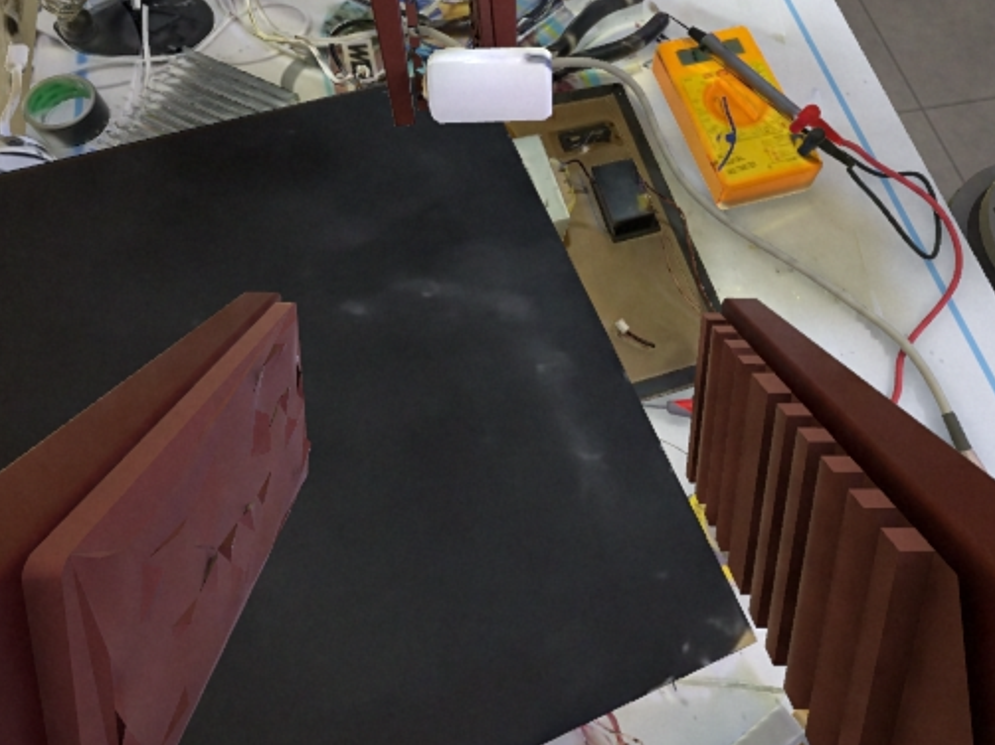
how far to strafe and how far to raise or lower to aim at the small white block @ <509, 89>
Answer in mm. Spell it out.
one millimetre to the right, then thirty-two millimetres up
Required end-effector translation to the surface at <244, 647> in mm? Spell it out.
fifty-one millimetres to the left, then seventy-three millimetres down, then thirty-nine millimetres forward
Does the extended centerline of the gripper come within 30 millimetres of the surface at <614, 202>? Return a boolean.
false
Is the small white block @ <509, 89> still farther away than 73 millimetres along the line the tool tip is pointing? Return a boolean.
false
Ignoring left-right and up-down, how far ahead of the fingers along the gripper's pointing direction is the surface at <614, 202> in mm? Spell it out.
three hundred sixty-four millimetres
